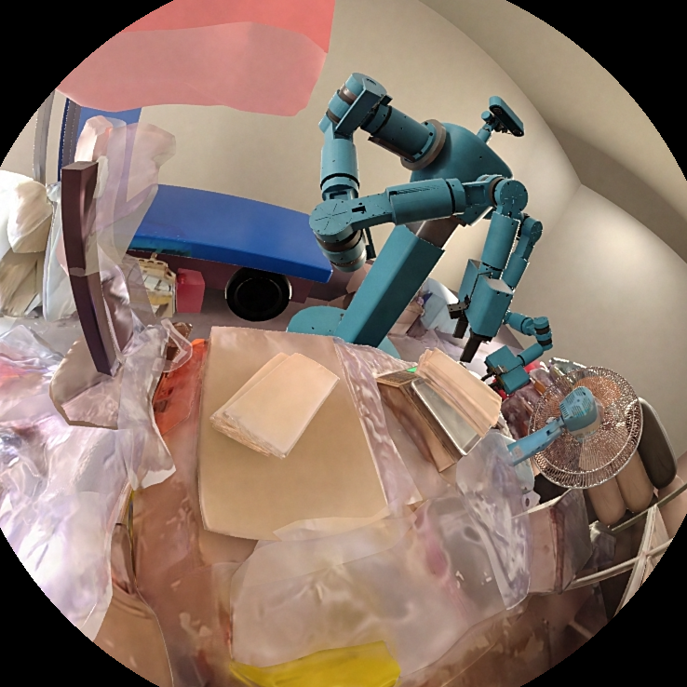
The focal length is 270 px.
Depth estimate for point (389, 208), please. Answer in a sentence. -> The camera is 37 centimetres from point (389, 208).
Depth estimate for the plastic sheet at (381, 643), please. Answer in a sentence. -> The camera is 24 centimetres from the plastic sheet at (381, 643).
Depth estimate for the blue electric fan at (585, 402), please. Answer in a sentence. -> The camera is 49 centimetres from the blue electric fan at (585, 402).
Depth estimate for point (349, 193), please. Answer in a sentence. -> The camera is 45 centimetres from point (349, 193).
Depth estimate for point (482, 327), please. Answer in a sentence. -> The camera is 39 centimetres from point (482, 327).
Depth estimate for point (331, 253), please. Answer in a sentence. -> The camera is 44 centimetres from point (331, 253).
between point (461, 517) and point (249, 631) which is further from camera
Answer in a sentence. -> Point (461, 517) is further away.
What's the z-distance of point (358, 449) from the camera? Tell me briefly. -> 54 centimetres.
